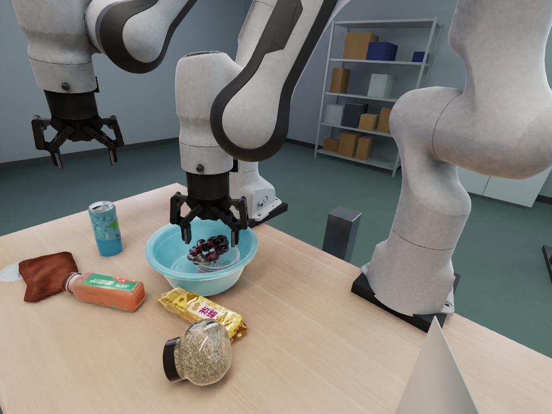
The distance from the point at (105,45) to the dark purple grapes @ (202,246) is 37.1 cm.
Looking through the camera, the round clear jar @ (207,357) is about 36.0 cm away.
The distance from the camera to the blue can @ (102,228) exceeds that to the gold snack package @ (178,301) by 11.2 cm.
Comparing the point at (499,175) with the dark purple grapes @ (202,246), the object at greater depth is the dark purple grapes @ (202,246).
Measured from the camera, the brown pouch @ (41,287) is 52.7 cm away.
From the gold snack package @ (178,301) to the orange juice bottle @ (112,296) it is 11.6 cm.
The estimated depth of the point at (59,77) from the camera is 45.4 cm.
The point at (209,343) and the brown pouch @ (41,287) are 39.3 cm apart.
